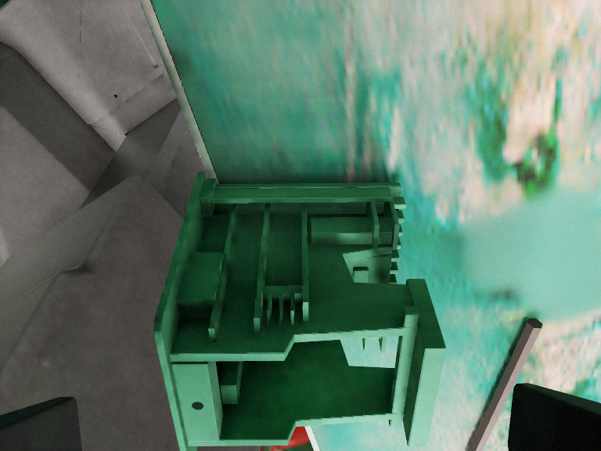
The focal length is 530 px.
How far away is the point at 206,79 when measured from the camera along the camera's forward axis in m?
0.134

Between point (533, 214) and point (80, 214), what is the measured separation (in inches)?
13.37

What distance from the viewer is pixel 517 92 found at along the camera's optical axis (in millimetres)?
136

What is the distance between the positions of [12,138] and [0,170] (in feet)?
0.127

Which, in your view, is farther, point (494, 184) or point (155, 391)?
point (155, 391)

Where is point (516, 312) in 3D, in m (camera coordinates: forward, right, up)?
(0.178, 0.072, -0.029)

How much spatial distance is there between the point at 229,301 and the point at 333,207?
4.4cm

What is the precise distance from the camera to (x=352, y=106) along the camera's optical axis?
138 millimetres

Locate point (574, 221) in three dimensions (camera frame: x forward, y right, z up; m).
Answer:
(0.158, 0.081, 0.001)

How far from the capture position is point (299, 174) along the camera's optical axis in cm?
14.9

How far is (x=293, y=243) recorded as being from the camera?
138 mm

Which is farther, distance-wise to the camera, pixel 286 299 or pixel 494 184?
pixel 494 184

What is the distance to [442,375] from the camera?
0.641 feet

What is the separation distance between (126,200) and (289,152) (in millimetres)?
253

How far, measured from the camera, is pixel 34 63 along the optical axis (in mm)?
627

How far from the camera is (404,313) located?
0.364 feet

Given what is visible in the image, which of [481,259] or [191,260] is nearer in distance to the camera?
[191,260]
